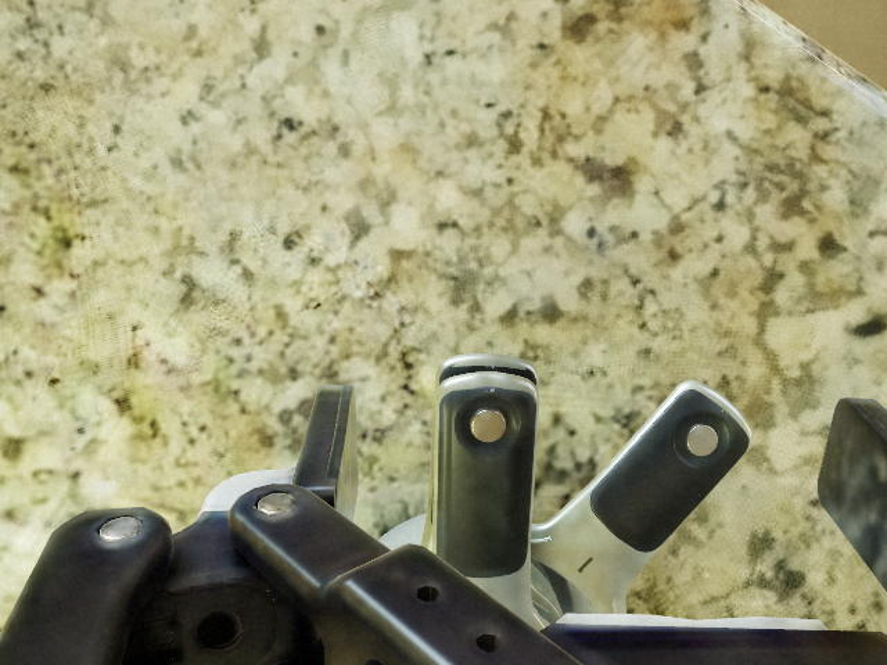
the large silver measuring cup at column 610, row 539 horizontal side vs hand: right
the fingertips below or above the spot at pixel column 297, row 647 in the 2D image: above
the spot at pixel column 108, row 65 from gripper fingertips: 18.3 cm
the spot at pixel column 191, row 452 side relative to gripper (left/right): left
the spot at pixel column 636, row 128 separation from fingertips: 12.8 cm
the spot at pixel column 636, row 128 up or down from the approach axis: up
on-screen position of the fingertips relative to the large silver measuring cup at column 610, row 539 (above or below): above
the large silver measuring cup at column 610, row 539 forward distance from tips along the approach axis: 4.0 cm
